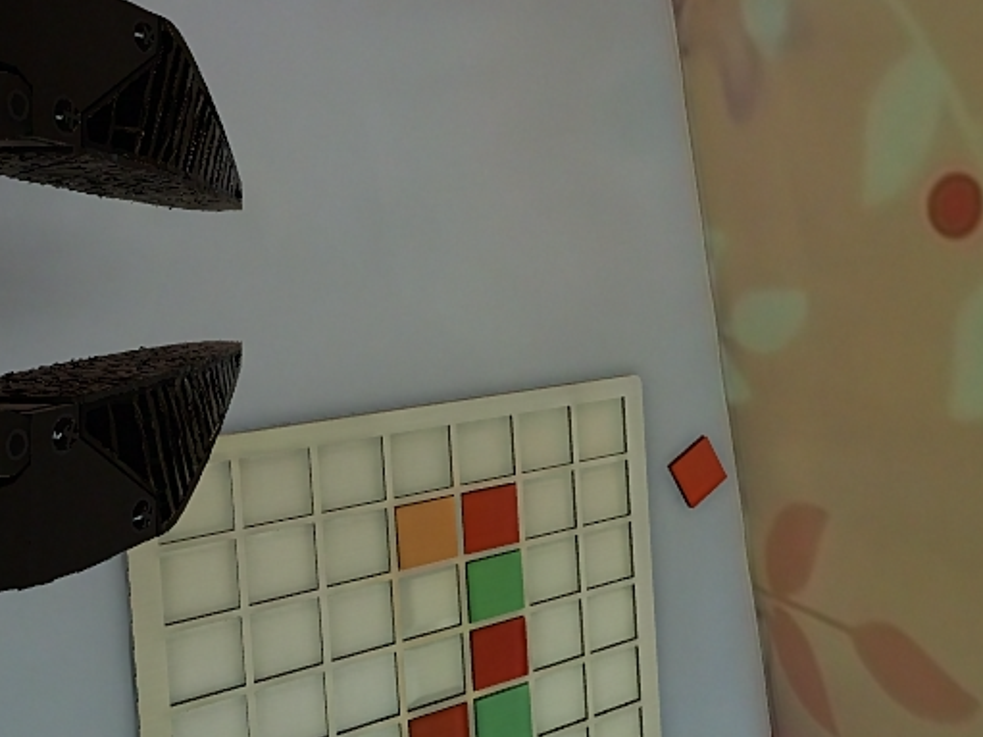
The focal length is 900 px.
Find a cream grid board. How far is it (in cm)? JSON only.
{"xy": [270, 659], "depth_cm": 34.1}
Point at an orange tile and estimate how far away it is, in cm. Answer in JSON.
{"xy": [433, 526], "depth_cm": 37.0}
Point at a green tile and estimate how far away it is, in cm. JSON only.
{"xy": [512, 712], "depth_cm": 38.7}
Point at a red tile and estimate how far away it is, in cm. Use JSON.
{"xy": [503, 649], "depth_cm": 38.5}
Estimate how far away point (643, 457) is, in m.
0.422
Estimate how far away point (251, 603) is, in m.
0.338
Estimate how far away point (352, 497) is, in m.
0.357
